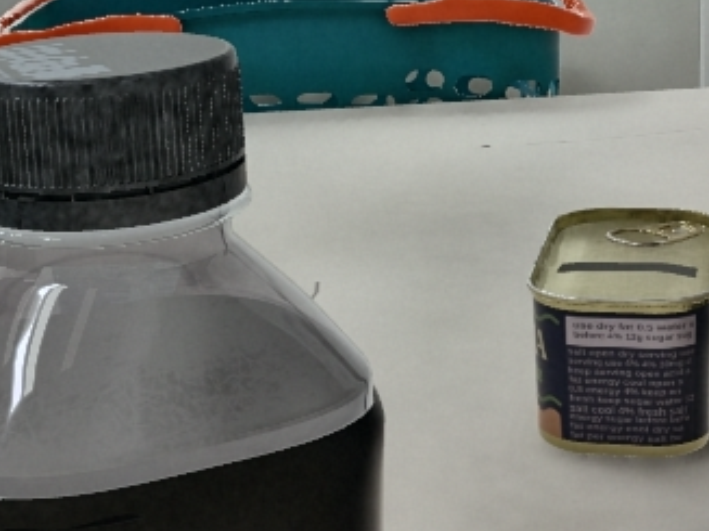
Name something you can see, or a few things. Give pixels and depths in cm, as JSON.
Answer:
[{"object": "rectangular tin", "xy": [662, 298], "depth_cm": 49.2}]

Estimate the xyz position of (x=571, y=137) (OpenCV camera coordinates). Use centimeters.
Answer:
(11.8, -7.0, 91.2)

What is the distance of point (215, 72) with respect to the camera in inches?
8.59

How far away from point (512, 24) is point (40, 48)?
2.599 feet

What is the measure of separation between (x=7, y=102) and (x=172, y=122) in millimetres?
21

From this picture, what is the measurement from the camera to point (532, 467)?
0.50 meters

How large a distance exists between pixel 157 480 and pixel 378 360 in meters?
0.38

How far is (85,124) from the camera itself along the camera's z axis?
0.21 metres

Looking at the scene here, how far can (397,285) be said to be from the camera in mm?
672

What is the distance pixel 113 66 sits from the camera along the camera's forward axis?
0.709ft

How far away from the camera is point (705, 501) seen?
1.538 ft

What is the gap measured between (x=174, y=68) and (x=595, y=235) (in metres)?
0.36

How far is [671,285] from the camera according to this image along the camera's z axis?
503mm

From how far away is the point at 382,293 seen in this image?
662 mm

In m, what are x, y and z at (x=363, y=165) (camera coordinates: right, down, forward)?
(0.004, -0.052, 0.871)
